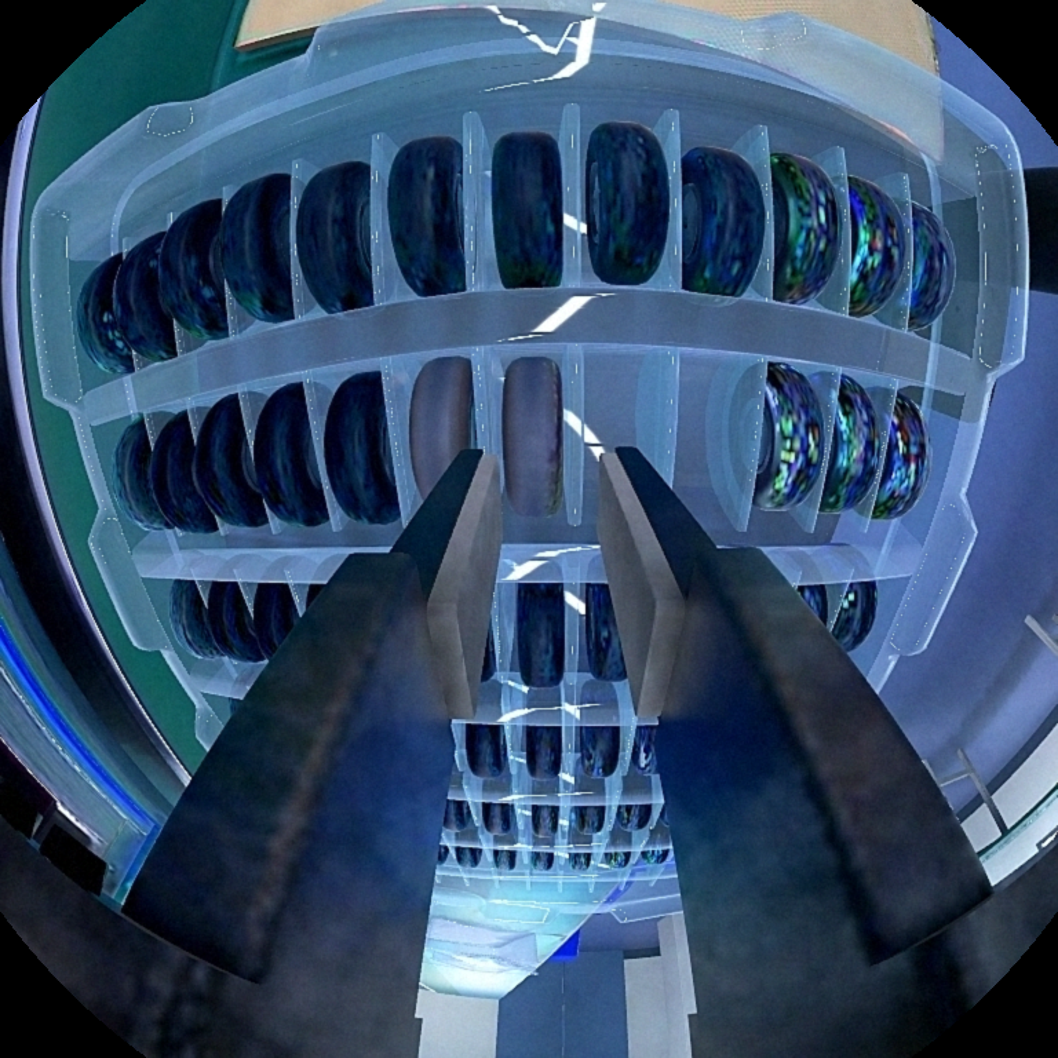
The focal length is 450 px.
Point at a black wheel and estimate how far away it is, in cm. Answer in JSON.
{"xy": [542, 480], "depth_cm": 10.3}
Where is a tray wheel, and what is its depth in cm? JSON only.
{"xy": [631, 223], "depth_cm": 7.6}
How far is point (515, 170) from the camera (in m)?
0.07
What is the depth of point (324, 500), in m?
0.12
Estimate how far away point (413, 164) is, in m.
0.07
